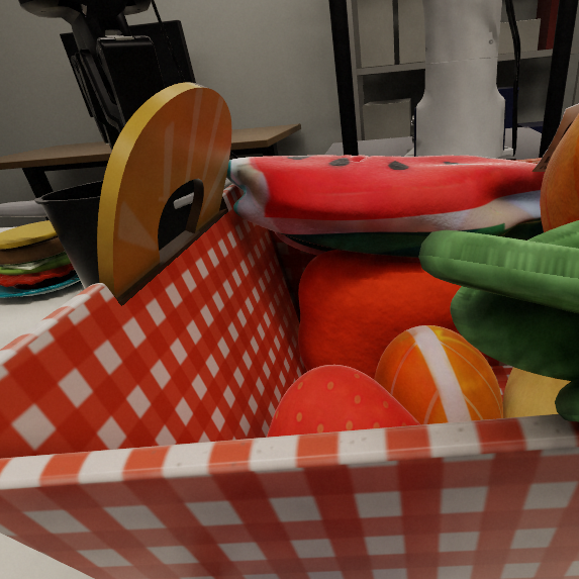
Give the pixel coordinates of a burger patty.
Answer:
[7, 258]

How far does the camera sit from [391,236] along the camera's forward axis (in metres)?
0.15

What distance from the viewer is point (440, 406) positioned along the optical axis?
0.397 feet

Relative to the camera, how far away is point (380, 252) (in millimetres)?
158

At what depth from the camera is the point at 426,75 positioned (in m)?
0.70

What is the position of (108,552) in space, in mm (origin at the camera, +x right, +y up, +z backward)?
(-26, -40, -64)

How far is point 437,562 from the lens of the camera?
5.8 cm

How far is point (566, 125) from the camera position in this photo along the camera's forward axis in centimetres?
13.4

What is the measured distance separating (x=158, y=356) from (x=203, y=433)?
2.4cm

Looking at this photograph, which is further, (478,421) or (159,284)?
(159,284)

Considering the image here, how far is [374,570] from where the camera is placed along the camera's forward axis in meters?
0.06

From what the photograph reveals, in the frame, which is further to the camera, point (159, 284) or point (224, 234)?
point (224, 234)

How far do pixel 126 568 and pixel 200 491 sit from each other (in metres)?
0.03

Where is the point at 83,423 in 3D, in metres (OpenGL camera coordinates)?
(-0.035, -0.025, -0.080)

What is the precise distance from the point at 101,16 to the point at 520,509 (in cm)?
33.3

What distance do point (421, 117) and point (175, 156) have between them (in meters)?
0.70

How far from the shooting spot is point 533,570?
58 millimetres
